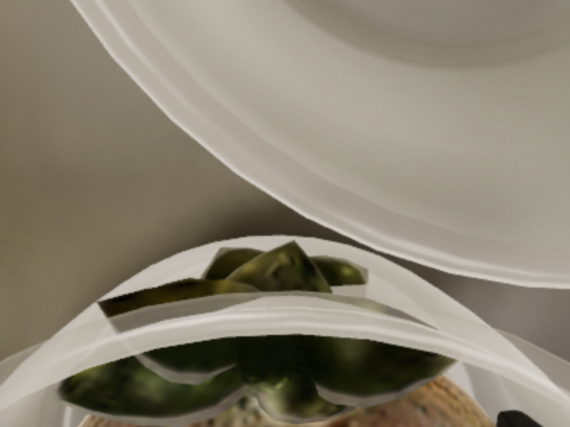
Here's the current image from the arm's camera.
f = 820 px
Of the surface at (60, 272) and the surface at (345, 374), which one is farther from the camera? Answer in a sentence.

The surface at (60, 272) is the farther one.

camera-to-surface at (44, 96) minus camera-to-surface at (263, 265) (meters)? Tell me briefly.

0.039 m, approximately.

If I'm looking through this camera, how far away is the surface at (133, 390) (meters)? Tell me briefly.

Roughly 0.084 m.

From this vantage point, how far off is the surface at (27, 20) (meters)? Tell me briefly.

Close to 0.119 m.

I'm wondering how far the surface at (27, 20) is from the surface at (345, 374). Measure in meters. Tell me briefly.

Just about 0.071 m.

How far is the surface at (263, 265) away from the surface at (60, 272) (meters)? Tell me briefly.

Best guess: 0.058 m.

what is distance of the surface at (391, 362) to the camera
Measure in meters. Tell me briefly.

Close to 0.084 m.

